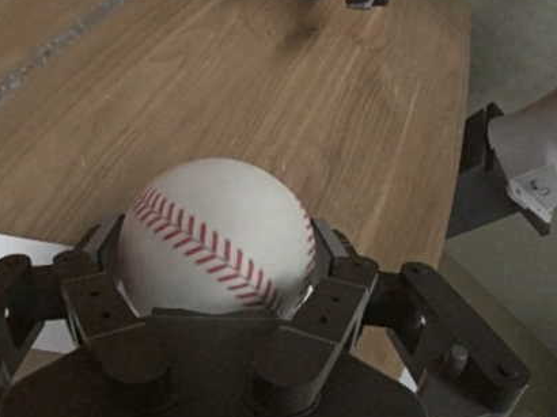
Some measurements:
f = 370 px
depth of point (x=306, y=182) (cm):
35.6
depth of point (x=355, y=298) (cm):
8.7
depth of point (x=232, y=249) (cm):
10.4
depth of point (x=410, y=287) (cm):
10.4
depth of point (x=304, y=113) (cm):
38.3
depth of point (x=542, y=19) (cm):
72.1
